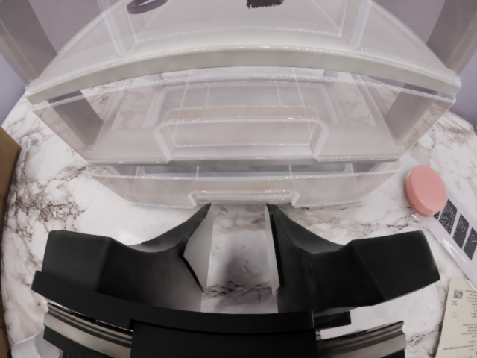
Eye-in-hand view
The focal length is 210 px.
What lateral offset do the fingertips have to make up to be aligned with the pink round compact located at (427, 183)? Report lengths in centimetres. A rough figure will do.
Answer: 20 cm to the right
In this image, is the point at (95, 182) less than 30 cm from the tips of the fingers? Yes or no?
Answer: yes
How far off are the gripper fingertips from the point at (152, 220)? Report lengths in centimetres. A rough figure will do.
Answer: 9 cm
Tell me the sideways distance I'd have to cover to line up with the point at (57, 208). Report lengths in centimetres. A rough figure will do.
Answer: 22 cm to the left
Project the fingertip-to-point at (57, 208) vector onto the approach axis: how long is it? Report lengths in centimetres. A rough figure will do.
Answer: 1 cm
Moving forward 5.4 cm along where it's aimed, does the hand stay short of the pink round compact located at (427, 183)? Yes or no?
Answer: no
